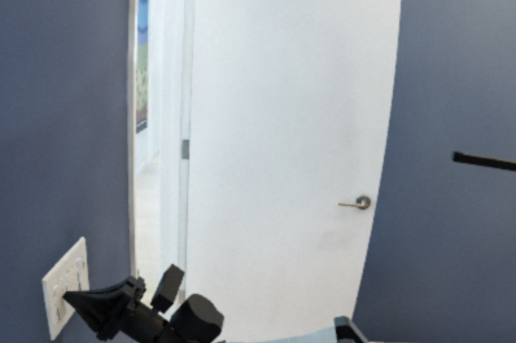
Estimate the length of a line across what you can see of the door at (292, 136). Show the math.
Physical span ≈ 80.5 cm
Edge pixels: (190, 132), (386, 140)
Span in pixels = √((386 - 190)² + (140 - 132)²) = 196 px
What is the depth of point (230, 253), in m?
1.991
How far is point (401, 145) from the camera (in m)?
1.878
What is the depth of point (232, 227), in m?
1.944
